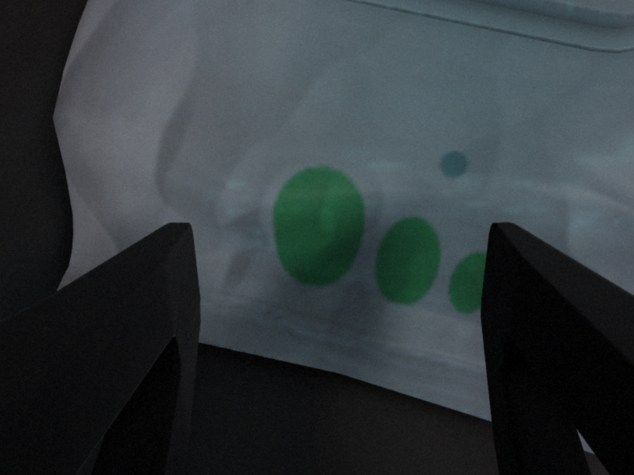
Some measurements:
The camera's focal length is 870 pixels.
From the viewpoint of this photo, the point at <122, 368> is 7cm away.
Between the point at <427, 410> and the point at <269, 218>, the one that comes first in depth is the point at <269, 218>.
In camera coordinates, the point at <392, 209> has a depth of 13cm.
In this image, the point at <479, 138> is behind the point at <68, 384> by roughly 7cm.
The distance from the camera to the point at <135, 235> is 14cm.
